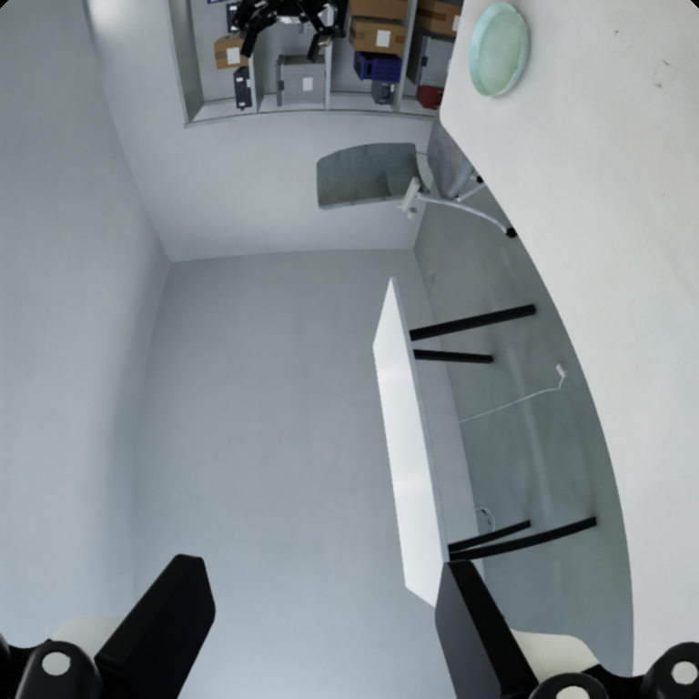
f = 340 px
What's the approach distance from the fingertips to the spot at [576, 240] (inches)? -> 10.8 inches.
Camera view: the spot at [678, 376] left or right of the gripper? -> Right.
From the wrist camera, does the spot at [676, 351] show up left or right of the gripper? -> Right.
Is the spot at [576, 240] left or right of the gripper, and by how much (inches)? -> Right: 11.4 inches.
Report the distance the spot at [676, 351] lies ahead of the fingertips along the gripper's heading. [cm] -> 14.1 centimeters.
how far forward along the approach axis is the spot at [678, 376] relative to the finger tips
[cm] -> 13.8 centimeters.
